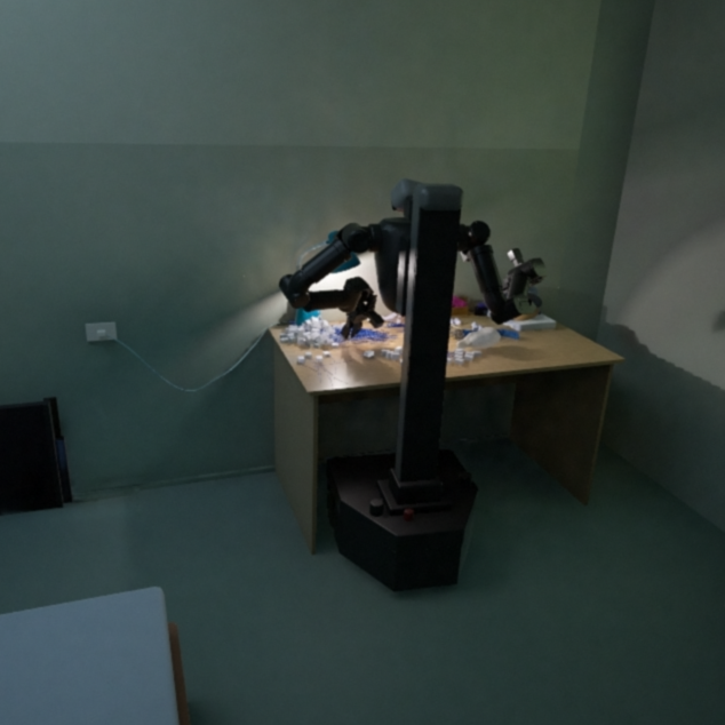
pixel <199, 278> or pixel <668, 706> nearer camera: pixel <668, 706>
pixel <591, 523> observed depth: 3.14 m
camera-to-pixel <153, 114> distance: 2.71 m
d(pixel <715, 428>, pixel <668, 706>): 1.36 m
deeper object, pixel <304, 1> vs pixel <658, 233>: pixel <658, 233>
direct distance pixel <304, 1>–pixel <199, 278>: 1.20 m
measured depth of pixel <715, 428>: 3.11 m
